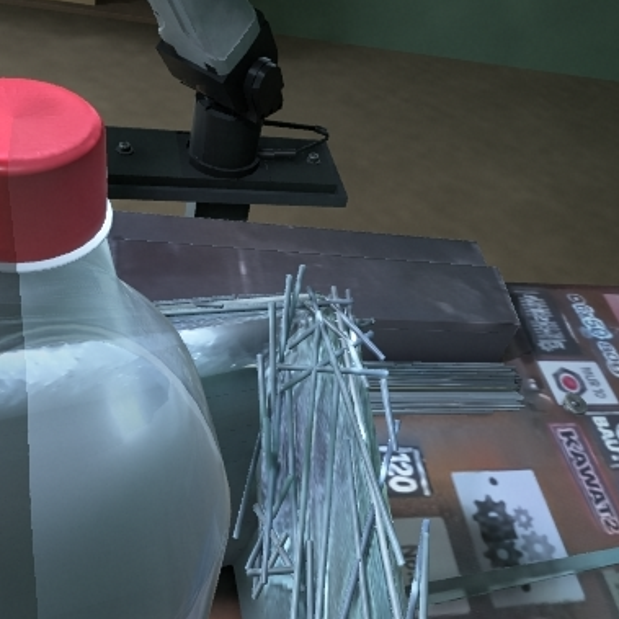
Where along the depth axis is the thin translucent greenish strip at column 507, row 578, counting from the camera?
approximately 453 millimeters
Where along the depth axis is pixel column 257, row 41, counting from the camera?
approximately 568 millimeters
Where along the depth axis is pixel column 610, row 472, counting from the camera?
approximately 532 millimeters
Where along the depth axis is pixel column 472, row 436, counting from the camera?
approximately 529 millimeters
Where along the depth axis is pixel column 123, row 170, counting from the camera?
approximately 641 millimeters
Where along the depth axis is pixel column 164, row 234, counting from the camera?
approximately 543 millimeters
